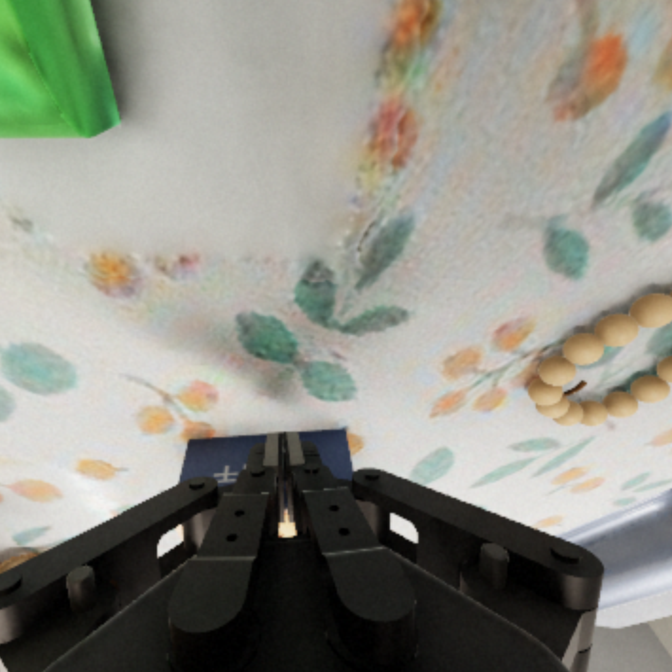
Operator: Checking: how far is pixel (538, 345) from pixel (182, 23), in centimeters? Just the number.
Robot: 18.1
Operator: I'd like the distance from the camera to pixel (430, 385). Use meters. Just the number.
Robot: 0.188
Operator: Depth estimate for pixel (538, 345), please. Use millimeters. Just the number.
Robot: 185
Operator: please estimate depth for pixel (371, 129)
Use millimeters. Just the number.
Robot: 117
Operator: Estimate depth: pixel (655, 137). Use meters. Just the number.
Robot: 0.138
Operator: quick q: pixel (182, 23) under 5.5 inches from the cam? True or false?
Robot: true
